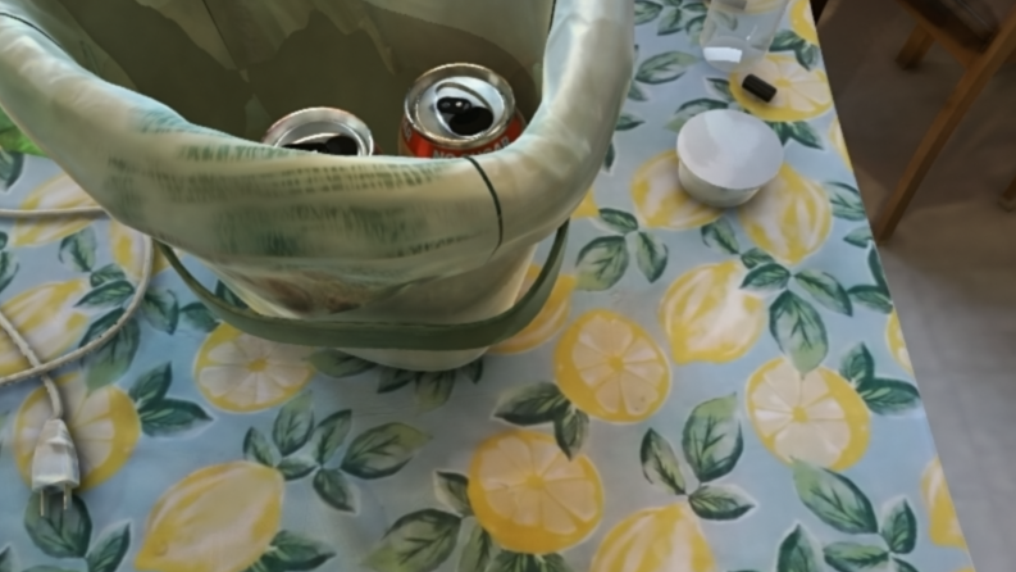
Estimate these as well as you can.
Prompt: Set the gripper width for the small tub: how wide is it?
Response: 7.3 centimetres

Prompt: Given the pale green container at pixel (304, 225) and the small tub, return the one closer to the camera.
Response: the pale green container

